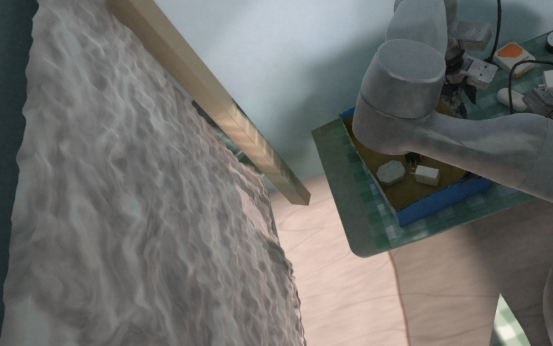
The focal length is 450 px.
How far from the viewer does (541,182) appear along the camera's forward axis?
492 mm

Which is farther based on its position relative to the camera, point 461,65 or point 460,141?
point 461,65

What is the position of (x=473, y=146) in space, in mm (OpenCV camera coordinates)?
(219, -29, 506)

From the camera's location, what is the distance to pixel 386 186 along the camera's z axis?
1.167 metres

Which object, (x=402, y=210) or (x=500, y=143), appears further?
(x=402, y=210)

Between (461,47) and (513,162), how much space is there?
0.406 m

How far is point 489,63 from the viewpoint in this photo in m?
0.890

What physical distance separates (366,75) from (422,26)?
161 millimetres

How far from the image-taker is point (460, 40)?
81.5cm

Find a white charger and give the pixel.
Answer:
(422, 174)

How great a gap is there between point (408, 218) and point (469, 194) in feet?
0.512

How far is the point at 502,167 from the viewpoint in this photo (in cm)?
50.1

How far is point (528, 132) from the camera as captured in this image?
1.604ft

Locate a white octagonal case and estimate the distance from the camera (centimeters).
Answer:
(387, 177), 115.4 centimeters

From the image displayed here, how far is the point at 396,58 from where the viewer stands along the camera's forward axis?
0.520 m

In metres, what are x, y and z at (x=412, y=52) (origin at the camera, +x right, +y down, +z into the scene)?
(0.160, -0.142, 0.535)

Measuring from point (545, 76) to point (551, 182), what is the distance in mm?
774

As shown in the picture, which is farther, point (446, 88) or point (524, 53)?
point (524, 53)

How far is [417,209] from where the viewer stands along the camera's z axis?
103.9cm
